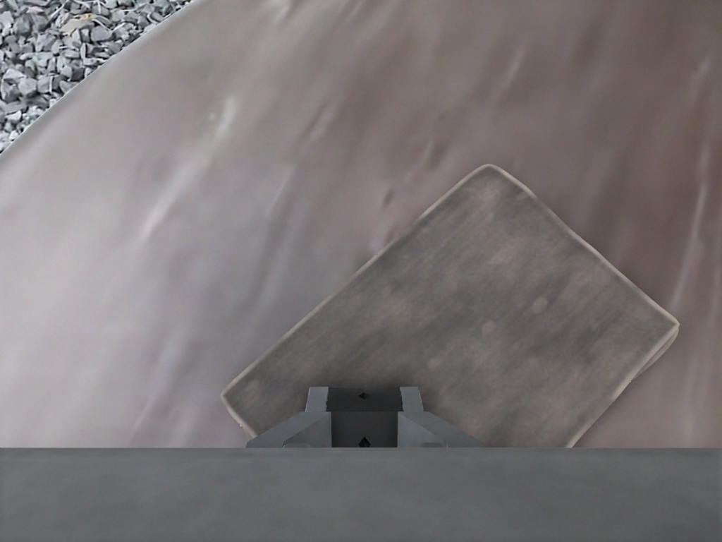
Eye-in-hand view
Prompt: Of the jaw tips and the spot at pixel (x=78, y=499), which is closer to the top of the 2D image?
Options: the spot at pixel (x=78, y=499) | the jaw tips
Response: the jaw tips

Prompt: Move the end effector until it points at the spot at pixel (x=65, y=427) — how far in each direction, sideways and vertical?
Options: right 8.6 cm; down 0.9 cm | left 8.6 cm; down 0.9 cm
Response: left 8.6 cm; down 0.9 cm

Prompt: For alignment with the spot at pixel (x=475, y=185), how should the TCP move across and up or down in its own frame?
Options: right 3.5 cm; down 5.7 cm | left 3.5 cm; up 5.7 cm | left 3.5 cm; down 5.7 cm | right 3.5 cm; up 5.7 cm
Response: right 3.5 cm; up 5.7 cm

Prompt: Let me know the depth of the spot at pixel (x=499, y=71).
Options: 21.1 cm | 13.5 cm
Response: 21.1 cm

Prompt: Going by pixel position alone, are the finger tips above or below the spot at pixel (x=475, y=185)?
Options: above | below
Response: below

